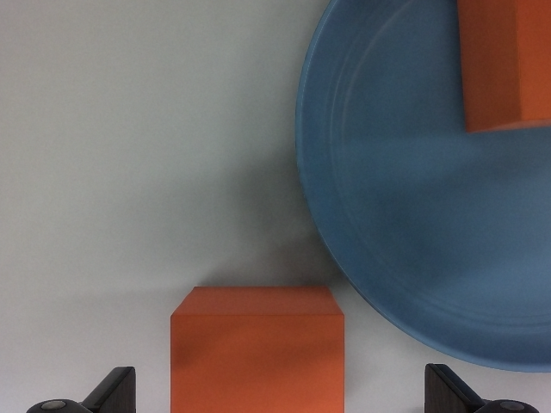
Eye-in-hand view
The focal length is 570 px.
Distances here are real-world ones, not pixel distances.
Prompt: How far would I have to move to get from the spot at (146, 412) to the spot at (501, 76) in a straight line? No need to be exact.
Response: 21 centimetres

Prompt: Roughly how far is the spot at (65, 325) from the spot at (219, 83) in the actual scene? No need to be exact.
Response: 13 centimetres

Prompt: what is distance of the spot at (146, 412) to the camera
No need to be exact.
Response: 26 centimetres

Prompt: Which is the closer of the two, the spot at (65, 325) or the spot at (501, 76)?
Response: the spot at (501, 76)

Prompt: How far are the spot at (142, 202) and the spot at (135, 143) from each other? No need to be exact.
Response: 3 centimetres

